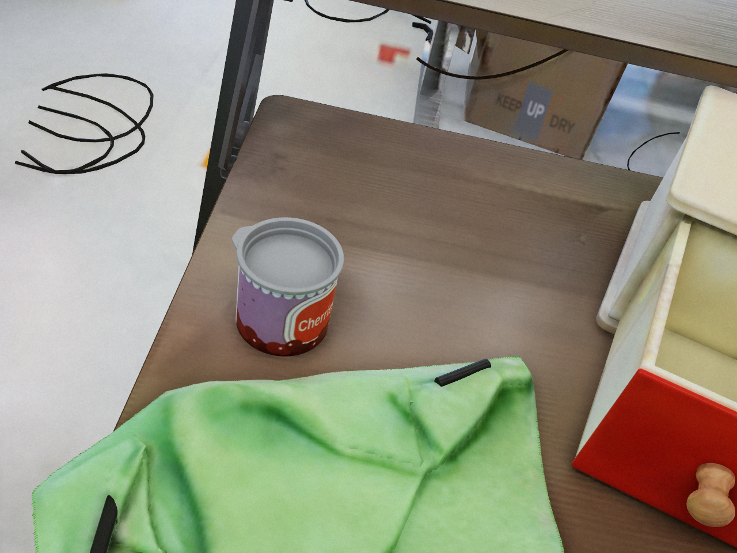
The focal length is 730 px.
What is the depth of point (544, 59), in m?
1.73
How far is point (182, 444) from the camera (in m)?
0.34
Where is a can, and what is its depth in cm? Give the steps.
Position in the image: (270, 286)
Endpoints: (286, 217), (293, 355)
Size in the image = √((293 - 286)² + (355 - 217)²) = 138 px
Physical size ≈ 7.9 cm
Distance = focal length × physical size / size in the image = 730 × 7.9 / 138 = 41.8 cm
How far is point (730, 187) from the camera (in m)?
0.42
